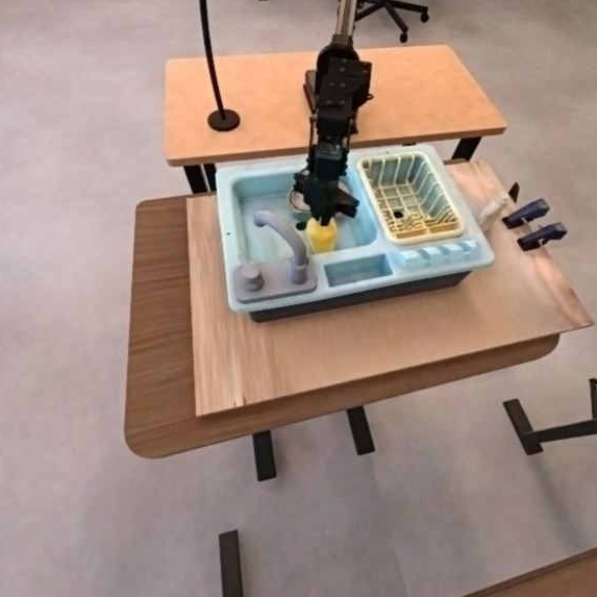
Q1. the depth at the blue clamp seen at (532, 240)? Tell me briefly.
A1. Close to 589 mm.

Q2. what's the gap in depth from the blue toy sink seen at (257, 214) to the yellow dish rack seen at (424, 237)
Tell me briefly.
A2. 84 mm more distance.

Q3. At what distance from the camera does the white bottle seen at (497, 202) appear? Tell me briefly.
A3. It's about 547 mm away.

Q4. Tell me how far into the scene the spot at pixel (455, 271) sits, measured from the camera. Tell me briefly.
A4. 498 mm from the camera.

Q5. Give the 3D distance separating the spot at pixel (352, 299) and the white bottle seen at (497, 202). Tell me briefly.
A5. Somewhere around 292 mm.

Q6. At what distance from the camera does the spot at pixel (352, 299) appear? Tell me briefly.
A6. 526 mm.

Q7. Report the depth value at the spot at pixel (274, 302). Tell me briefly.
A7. I'd estimate 468 mm.

